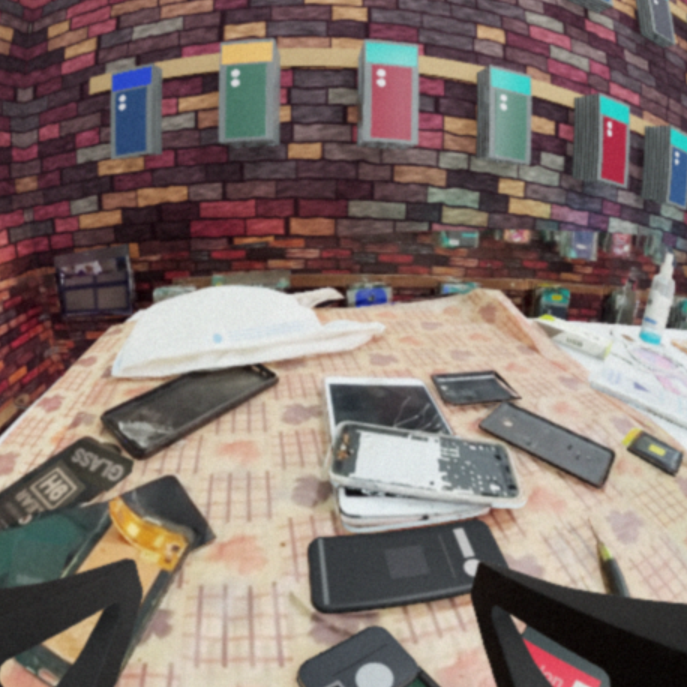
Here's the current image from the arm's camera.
Query: How far does the hand have to reach forward to get level with the screen guard at (x=42, y=552)?
Result: 8.0 centimeters
Query: How far in the gripper's pointing direction does the black rounded slab at (x=440, y=555) lie beyond the fingertips?
Result: 9.8 centimeters
Query: Tell me how much farther the gripper must advance to line up with the white carry bag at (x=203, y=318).
Result: 40.6 centimeters
Query: Determine whether point (x=684, y=558) is within 20 centimeters of the end-effector fingertips. Return a boolean.
Result: false
Query: I need to line up with the small black cover at (x=479, y=384). How far sideways?
Result: right by 18.6 centimeters
Query: How should I move — left/right, up/down — so the gripper aims at point (x=275, y=374)?
Result: left by 3.8 centimeters, then up by 1.0 centimeters
